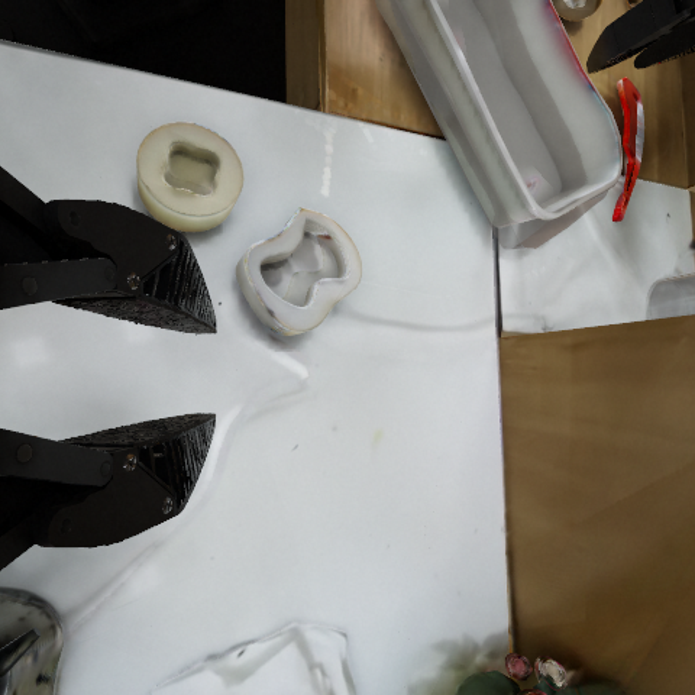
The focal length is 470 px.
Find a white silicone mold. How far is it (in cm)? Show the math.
Position in the image: (287, 267)
Edges: (253, 310), (348, 234)
Span in the image = sqrt((348 - 253)^2 + (310 - 234)^2) = 122 px
Actual span ≈ 8.8 cm
Depth = focal length * actual span / span in the image = 470 * 8.8 / 122 = 33.9 cm
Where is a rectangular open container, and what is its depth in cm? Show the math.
Position in the image: (532, 113)
Edges: (441, 131), (579, 60)
Span in the image = sqrt((579 - 441)^2 + (131 - 60)^2) = 155 px
Actual span ≈ 13.4 cm
Depth = focal length * actual span / span in the image = 470 * 13.4 / 155 = 40.6 cm
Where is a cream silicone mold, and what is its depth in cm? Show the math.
Position in the image: (187, 196)
Edges: (190, 121), (190, 231)
Span in the image = 231 - 121 = 110 px
Actual span ≈ 7.0 cm
Depth = focal length * actual span / span in the image = 470 * 7.0 / 110 = 29.9 cm
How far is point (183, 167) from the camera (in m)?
0.32
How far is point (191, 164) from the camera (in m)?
0.32
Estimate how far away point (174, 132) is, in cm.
30.3
